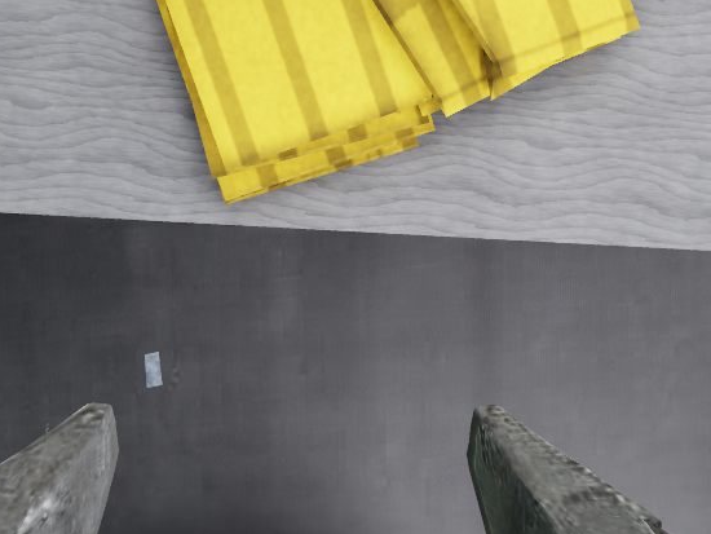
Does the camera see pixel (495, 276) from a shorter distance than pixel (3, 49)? No.
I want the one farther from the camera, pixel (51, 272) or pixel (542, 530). pixel (51, 272)
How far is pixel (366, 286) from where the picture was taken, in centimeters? 42.7
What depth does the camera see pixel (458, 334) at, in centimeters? 43.3
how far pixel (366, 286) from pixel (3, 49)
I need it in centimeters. 20.3
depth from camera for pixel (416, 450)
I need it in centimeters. 43.9
